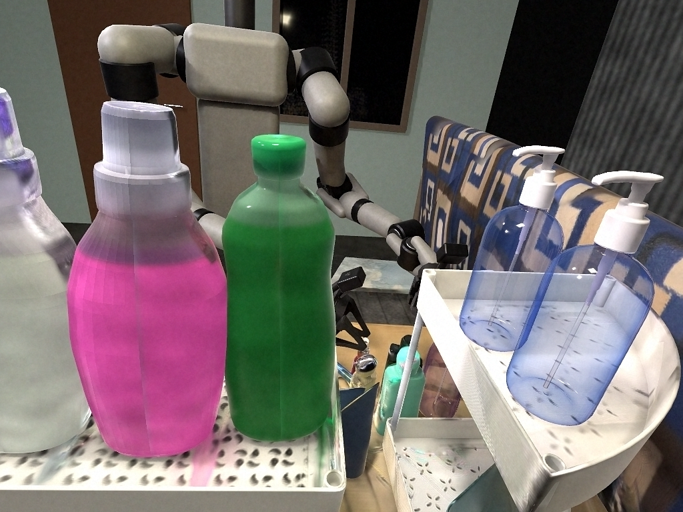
Prompt: Pick the nearer of the spot at pixel (212, 502) and the spot at pixel (328, 77).
Options: the spot at pixel (328, 77) | the spot at pixel (212, 502)
Response: the spot at pixel (212, 502)

Prompt: Find the distance between the spot at pixel (467, 443) and the camera.
Options: 60.3 cm | 246.8 cm | 122.0 cm | 499.1 cm
Response: 60.3 cm

Prompt: From this vantage point, how far off is the spot at pixel (11, 484)?
Options: 25.4 cm | 118.2 cm | 54.8 cm | 255.1 cm
Response: 25.4 cm

